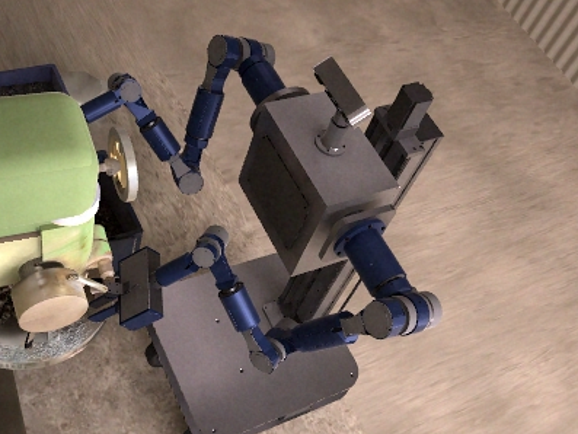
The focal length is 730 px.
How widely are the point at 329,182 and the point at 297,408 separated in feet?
3.120

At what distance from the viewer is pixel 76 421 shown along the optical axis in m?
2.306

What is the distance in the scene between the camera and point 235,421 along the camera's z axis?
2079 mm

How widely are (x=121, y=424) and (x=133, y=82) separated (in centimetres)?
125.2

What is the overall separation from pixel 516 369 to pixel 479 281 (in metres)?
0.395

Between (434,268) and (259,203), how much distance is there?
158.6 centimetres

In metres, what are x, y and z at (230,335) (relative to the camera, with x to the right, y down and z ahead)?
(-0.179, 0.365, 2.236)

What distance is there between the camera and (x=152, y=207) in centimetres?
287.3

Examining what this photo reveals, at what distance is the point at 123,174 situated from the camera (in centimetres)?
134.0

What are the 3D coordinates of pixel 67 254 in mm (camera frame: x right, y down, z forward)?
(-370, 62, 1204)

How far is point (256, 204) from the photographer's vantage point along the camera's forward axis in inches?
65.95

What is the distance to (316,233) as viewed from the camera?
149.1 cm

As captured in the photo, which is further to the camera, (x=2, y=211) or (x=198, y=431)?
(x=198, y=431)

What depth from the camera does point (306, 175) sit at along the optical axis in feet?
4.759

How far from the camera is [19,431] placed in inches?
86.32

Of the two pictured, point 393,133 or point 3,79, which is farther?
point 3,79

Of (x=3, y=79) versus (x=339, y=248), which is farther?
(x=3, y=79)

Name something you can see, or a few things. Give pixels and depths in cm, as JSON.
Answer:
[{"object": "blue crate", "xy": [31, 75], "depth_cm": 230.0}]
